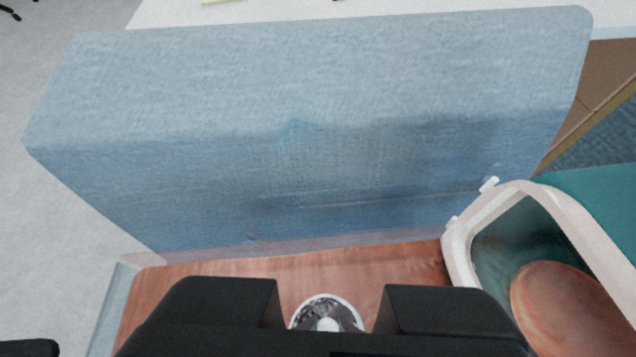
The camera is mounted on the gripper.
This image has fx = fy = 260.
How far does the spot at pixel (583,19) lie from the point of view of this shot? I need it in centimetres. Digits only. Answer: 28.2
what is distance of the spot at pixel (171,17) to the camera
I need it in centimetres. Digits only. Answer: 56.1
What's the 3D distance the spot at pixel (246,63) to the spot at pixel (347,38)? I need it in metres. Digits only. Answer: 0.107
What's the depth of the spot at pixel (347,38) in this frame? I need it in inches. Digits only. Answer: 10.6
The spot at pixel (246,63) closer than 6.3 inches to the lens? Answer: No
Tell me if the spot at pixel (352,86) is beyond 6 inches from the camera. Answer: Yes
